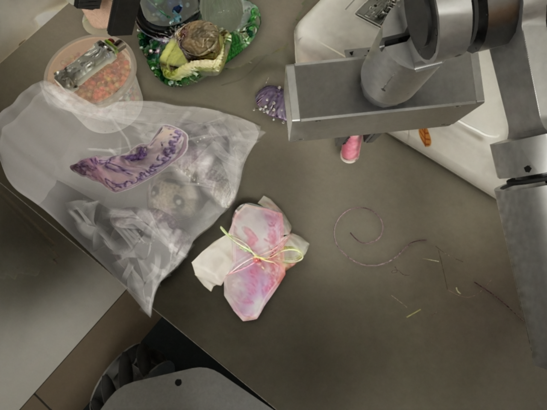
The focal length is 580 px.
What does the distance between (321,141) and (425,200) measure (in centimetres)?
14.1

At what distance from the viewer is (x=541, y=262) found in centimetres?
28.6

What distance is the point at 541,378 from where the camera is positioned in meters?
0.553

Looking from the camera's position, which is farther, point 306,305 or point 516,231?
point 306,305

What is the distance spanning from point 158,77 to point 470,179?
0.406 metres

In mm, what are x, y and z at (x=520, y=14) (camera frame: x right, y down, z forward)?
(117, -90, 276)

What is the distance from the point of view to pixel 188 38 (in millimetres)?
718

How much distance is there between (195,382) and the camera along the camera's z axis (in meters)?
1.022

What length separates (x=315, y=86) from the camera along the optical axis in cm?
42.7

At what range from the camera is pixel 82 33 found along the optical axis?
0.814 m

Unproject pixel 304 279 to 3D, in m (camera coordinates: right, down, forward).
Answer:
(0.033, 0.080, 0.621)

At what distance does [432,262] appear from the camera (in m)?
0.615

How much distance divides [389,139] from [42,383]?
1079mm

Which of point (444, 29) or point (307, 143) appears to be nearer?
point (444, 29)

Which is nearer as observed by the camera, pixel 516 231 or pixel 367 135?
pixel 516 231

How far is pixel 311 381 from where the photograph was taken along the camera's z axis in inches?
22.61

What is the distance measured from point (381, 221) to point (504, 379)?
0.198m
